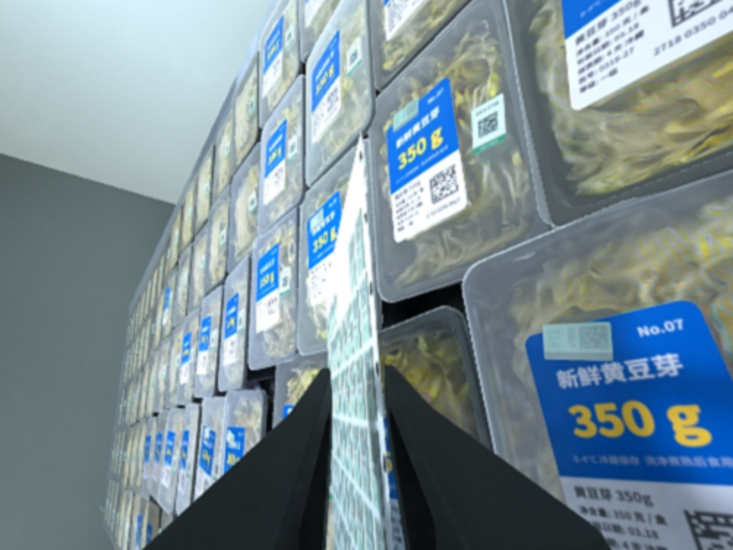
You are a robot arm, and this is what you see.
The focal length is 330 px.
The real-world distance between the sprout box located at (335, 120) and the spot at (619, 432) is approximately 33 centimetres.
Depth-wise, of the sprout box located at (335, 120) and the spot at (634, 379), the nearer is the spot at (634, 379).
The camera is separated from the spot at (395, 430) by 10 centimetres.
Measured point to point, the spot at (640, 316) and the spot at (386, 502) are 12 centimetres apart.
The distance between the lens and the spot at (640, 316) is 13 centimetres.
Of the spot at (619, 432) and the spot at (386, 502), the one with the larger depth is the spot at (619, 432).
